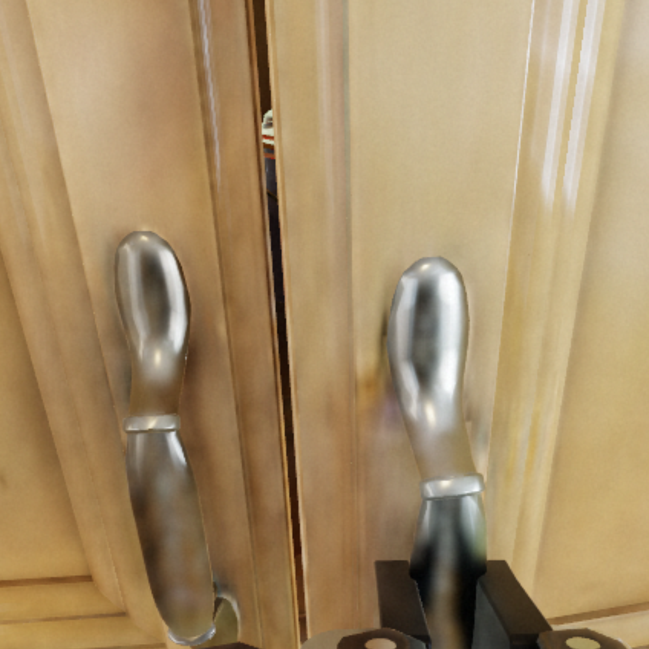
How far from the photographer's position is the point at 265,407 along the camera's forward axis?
6.60 inches

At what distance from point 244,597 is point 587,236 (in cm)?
13.5

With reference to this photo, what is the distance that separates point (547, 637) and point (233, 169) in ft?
0.338

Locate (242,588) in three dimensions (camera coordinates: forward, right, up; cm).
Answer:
(18.9, -2.3, -7.4)

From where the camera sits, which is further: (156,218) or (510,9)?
(156,218)

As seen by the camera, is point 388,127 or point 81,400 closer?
point 388,127

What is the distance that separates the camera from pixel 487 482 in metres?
0.140

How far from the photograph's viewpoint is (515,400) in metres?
0.132

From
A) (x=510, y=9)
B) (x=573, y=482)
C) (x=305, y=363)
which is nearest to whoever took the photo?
(x=510, y=9)

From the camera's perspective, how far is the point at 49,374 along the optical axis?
0.164 meters

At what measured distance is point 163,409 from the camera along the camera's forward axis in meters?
0.139

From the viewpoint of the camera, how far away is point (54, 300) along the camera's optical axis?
15.2 centimetres

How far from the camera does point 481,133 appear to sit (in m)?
0.106

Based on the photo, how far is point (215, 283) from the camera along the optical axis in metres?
0.148

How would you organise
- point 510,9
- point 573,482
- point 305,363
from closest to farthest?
point 510,9 → point 305,363 → point 573,482

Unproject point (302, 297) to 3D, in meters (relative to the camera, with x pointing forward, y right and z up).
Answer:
(0.119, -0.004, 0.005)

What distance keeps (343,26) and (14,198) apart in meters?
0.083

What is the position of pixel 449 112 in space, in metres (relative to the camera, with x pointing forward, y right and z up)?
(0.103, 0.019, 0.032)

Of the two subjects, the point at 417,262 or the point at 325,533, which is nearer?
the point at 417,262

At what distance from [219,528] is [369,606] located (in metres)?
0.049

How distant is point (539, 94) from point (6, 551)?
0.183 meters

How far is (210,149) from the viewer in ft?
0.448

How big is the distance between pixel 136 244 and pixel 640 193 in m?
0.099
